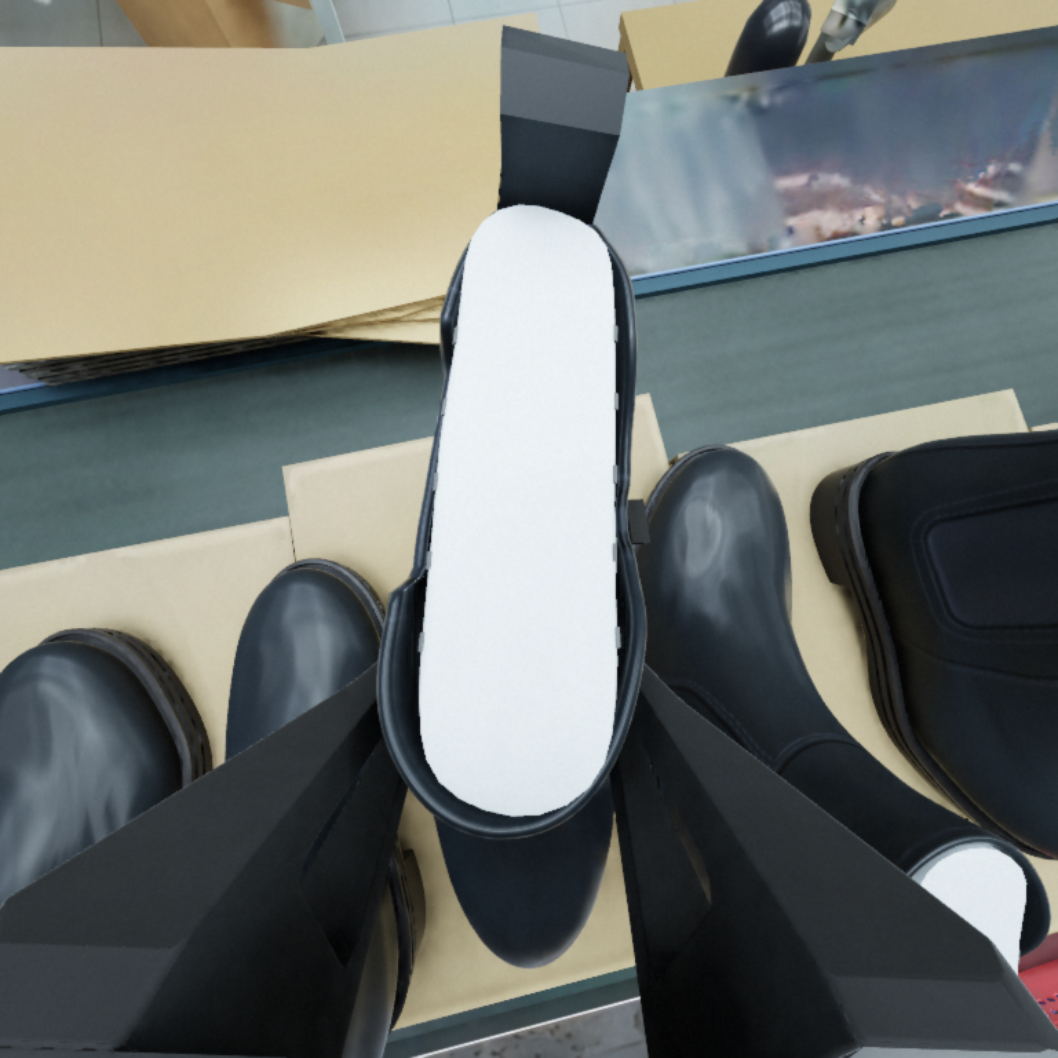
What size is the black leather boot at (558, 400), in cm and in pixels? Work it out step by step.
True span ≈ 25.0 cm
Edges: (464, 914), (622, 52)
Apparent span = sqrt((622 - 464)^2 + (914 - 52)^2) = 876 px
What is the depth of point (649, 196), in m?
0.413
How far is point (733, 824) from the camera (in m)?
0.046
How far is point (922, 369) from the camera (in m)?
0.408
